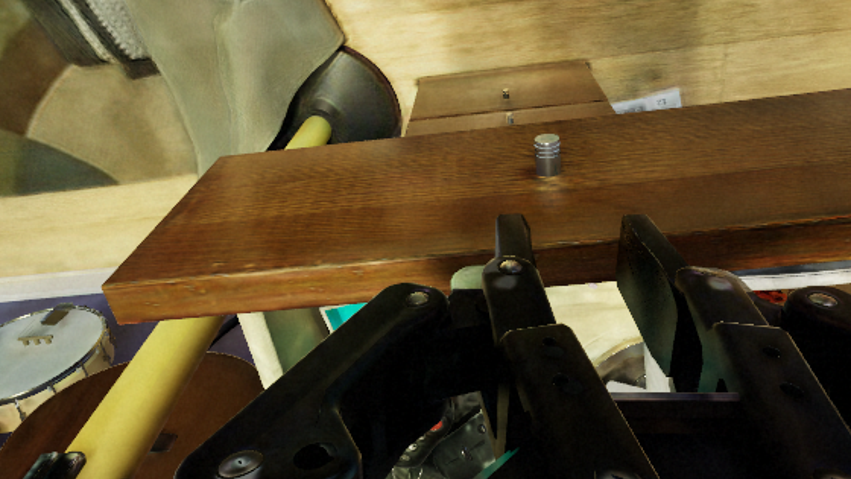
Which of the spot at x=628, y=126 and the spot at x=652, y=385 has the smaller distance to the fingertips?
The spot at x=628, y=126
Which side of the fingers is the spot at x=725, y=230 on, and how far over? Report lengths in mm.
61 mm to the right
What is the depth gap between the gripper fingertips and the spot at x=725, y=230, along the approach direction only? Report lengths in mm.
~38 mm
